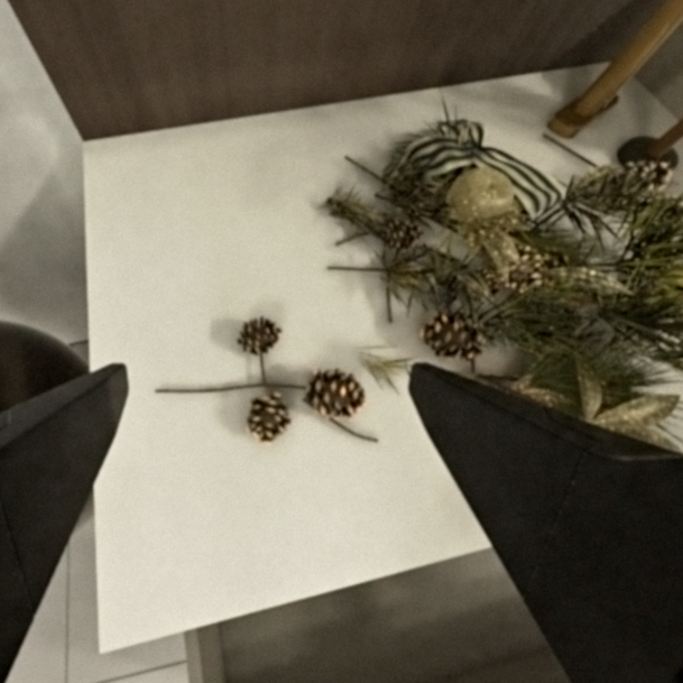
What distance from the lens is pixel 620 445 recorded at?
0.251 feet

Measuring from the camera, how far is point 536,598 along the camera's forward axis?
8.5cm

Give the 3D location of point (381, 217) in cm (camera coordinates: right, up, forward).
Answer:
(3.0, 15.3, 42.7)

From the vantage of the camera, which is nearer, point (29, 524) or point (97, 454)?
point (29, 524)

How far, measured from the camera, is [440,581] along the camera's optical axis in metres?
0.509

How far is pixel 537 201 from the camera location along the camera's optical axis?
1.365ft

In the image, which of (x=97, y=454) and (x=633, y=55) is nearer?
(x=97, y=454)

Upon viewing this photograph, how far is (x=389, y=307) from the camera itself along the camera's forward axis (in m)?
0.388

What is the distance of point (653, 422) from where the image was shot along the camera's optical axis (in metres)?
0.362

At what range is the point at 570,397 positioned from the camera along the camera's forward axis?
0.382 m

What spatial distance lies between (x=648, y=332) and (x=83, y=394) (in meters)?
0.440

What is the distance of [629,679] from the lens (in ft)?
0.235

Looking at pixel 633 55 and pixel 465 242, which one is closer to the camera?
pixel 465 242

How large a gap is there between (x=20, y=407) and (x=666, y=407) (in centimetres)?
44.1

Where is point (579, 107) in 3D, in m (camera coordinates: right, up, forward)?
(0.292, 0.325, 0.545)

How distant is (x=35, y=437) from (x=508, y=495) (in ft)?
0.311

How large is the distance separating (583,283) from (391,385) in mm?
201

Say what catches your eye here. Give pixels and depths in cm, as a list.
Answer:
- yellow wooden carving (606,95): 52.7 cm
- pinecone twig (332,394): 31.8 cm
- gold leaf pine sprig (603,397): 36.9 cm
- gold apple sprig (476,212): 39.5 cm
